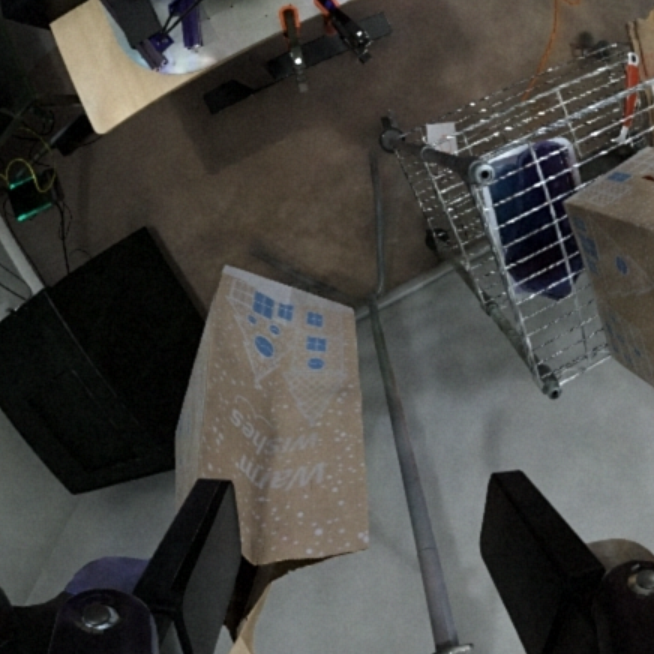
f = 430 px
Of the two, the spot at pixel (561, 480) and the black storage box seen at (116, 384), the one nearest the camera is the spot at pixel (561, 480).
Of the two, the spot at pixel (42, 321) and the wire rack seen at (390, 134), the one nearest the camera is the spot at pixel (42, 321).
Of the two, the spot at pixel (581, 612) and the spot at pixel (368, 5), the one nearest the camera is the spot at pixel (581, 612).
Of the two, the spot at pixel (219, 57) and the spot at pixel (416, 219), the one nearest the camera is the spot at pixel (219, 57).
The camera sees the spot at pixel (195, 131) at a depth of 134.4 cm.
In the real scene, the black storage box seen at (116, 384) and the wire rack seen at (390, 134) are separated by 108.8 cm, point to point.
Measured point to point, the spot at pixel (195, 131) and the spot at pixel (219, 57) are 91.1 cm apart.
